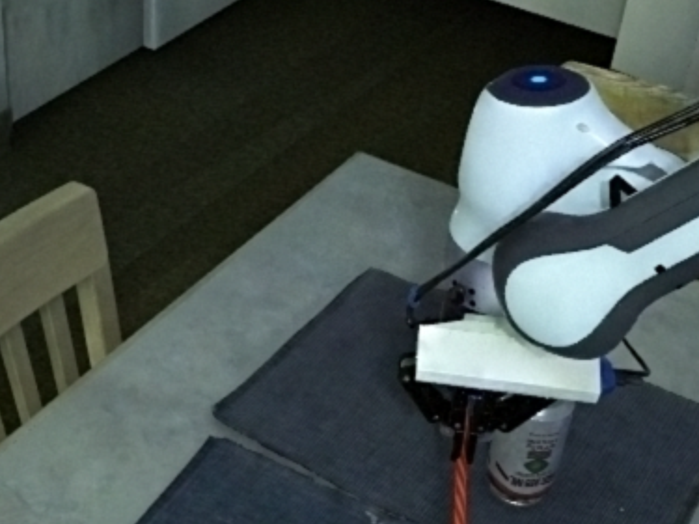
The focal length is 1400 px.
> From where the camera sits, does point (671, 142) lie nearer than point (478, 506)? Yes or no?
No
> Checking: how far is point (0, 366) from my camera right now?
8.4 ft
> The chair at pixel (64, 224) — depth?
4.8 ft
> How far from the camera would you say point (537, 401) is?
3.7 ft
> How much distance separates the camera from point (686, 271)?
2.8 ft
> In this image, is point (366, 237) over 11 ft away from the camera? Yes or no?
No
> distance point (537, 401) and the chair at pixel (64, 224)
1.9 ft
